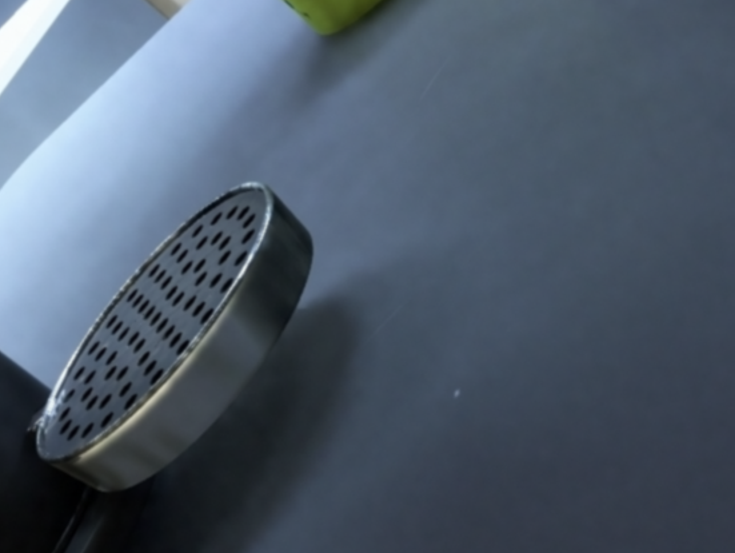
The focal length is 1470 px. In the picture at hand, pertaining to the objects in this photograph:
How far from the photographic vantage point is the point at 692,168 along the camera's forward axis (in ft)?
0.95

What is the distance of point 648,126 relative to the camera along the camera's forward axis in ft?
1.04

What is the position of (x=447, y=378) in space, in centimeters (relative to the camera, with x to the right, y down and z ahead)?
(1.7, 2.2, 31.3)

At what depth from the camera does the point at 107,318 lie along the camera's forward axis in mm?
414

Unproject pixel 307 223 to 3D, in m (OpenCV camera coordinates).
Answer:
(-0.018, -0.016, 0.452)

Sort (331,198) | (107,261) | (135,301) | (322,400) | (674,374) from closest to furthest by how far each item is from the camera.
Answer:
1. (674,374)
2. (322,400)
3. (135,301)
4. (331,198)
5. (107,261)

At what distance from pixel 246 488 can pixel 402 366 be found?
0.175ft

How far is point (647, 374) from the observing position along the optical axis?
256 mm

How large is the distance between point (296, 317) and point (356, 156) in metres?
0.07

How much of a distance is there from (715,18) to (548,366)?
0.10 meters

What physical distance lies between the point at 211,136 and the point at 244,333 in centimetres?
29.7

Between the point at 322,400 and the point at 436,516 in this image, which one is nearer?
the point at 436,516

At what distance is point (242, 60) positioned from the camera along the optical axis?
680 mm

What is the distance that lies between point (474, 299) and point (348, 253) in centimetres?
8.6

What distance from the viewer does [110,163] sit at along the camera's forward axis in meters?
0.77

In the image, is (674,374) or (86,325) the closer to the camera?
(674,374)

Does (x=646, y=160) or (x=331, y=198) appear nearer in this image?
(x=646, y=160)

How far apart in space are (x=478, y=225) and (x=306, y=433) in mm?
64

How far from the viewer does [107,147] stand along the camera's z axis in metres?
0.80

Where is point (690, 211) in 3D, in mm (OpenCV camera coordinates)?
(61, -12, 281)

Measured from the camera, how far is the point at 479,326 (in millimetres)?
317

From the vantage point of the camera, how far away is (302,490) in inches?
13.05

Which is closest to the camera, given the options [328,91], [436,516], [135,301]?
[436,516]
